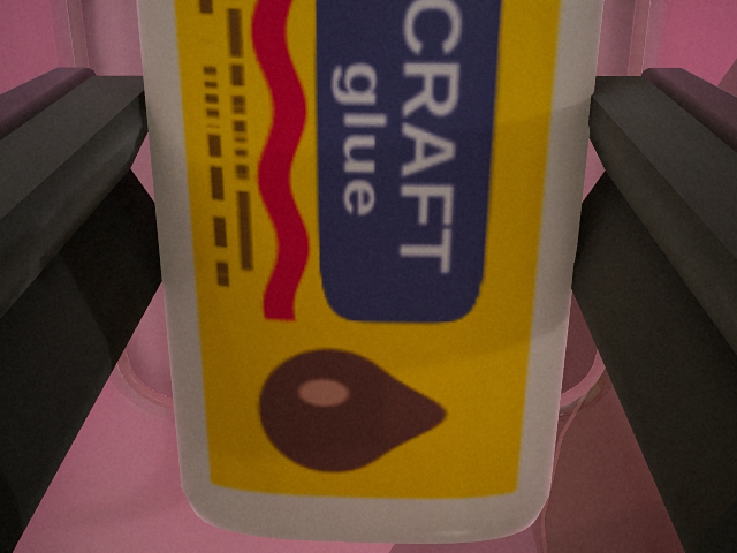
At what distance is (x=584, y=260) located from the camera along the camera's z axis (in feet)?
0.318

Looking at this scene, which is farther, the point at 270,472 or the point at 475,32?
the point at 270,472

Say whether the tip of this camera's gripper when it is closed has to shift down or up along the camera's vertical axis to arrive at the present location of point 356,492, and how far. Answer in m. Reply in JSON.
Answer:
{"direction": "down", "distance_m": 0.038}

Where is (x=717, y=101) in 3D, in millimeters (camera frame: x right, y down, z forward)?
(32, -16, 85)

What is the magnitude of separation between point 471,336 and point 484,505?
0.022 m

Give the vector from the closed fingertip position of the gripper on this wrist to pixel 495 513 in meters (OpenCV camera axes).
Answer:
(0.015, 0.041, 0.001)

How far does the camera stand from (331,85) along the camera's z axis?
0.086m

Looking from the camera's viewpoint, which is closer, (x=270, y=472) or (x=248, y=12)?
(x=248, y=12)

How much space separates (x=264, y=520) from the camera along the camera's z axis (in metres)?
0.108

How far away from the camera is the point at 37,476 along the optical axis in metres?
0.066

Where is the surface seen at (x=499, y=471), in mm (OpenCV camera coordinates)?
(15, 22, 105)

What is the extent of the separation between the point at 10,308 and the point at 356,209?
0.034m

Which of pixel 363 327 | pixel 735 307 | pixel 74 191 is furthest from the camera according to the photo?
pixel 363 327

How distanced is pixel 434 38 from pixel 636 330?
32 millimetres

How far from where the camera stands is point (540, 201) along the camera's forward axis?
0.092 meters

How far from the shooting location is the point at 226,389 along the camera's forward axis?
101 millimetres

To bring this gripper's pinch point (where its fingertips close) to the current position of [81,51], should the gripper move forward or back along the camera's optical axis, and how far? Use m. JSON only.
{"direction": "forward", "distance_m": 0.047}

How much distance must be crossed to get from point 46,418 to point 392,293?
0.038 metres

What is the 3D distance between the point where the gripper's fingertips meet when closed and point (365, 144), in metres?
0.018

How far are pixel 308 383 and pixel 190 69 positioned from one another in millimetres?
35

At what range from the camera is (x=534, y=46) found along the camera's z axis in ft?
0.279

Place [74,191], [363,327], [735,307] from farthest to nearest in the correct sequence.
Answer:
1. [363,327]
2. [74,191]
3. [735,307]

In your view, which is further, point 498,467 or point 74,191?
point 498,467

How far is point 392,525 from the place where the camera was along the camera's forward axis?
107 mm

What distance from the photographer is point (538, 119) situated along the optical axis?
8.8 centimetres

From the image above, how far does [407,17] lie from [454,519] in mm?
57

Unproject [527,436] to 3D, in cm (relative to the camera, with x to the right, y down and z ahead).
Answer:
(1.8, 1.8, 10.4)
